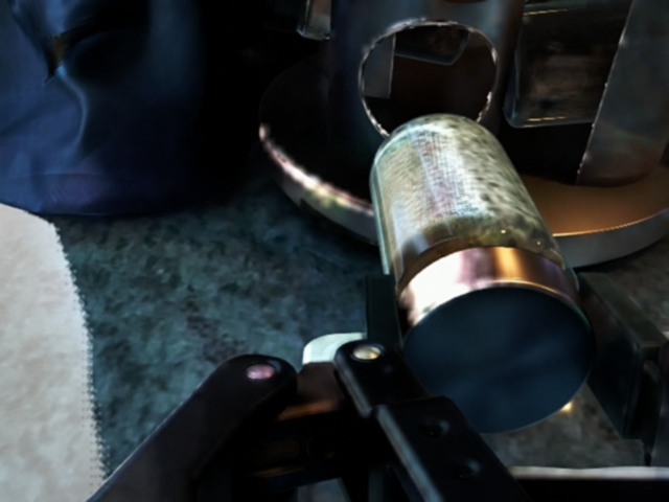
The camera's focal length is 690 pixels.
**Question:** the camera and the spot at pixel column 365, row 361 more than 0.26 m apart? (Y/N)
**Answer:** N

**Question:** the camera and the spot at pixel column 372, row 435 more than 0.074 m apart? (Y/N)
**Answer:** Y

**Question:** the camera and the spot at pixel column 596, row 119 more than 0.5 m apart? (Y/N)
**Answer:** N

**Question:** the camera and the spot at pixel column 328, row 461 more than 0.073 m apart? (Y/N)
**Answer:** Y

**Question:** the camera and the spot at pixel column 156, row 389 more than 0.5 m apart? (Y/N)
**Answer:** N

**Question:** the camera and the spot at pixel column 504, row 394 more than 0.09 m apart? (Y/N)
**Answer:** Y

